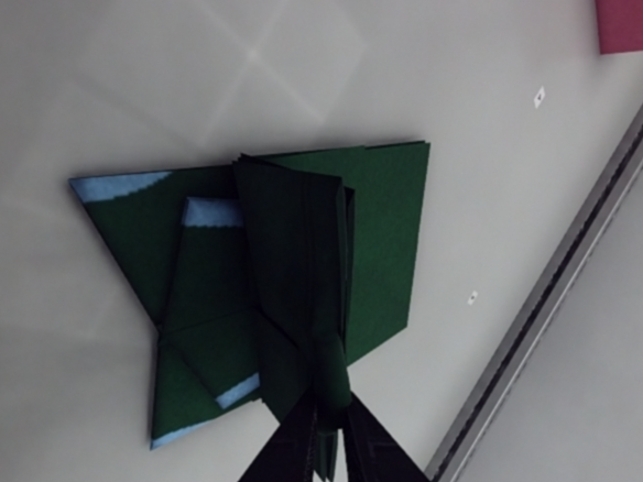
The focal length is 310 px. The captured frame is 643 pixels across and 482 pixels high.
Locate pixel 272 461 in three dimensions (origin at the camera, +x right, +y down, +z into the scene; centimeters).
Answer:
(-1.3, 5.9, 8.3)

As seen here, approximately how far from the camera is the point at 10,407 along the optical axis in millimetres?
152

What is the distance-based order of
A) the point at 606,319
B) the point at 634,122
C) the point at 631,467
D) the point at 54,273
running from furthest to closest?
the point at 634,122
the point at 606,319
the point at 631,467
the point at 54,273

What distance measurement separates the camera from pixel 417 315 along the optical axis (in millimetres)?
337

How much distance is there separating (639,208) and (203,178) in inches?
25.95

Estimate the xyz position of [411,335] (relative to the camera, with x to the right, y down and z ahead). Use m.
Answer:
(0.099, 0.104, 0.343)

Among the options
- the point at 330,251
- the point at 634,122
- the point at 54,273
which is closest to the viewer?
the point at 330,251

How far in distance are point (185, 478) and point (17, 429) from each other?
12.0 cm

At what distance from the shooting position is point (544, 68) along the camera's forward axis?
12.37 inches

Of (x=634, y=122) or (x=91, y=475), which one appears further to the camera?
(x=634, y=122)

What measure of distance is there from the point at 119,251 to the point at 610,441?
618 millimetres

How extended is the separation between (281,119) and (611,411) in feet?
1.91

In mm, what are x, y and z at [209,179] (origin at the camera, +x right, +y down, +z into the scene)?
(-57, -31, 159)

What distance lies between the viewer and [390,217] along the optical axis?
0.753 ft

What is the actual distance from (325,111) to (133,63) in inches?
3.98

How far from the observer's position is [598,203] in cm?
51.1

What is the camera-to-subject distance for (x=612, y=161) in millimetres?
510

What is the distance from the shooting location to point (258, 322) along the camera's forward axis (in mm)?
192

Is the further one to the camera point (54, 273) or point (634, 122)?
point (634, 122)

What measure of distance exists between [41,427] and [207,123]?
17.9 cm

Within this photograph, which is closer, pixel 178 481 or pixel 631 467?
pixel 178 481

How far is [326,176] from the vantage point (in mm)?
100

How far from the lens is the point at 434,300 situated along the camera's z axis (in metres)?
0.35
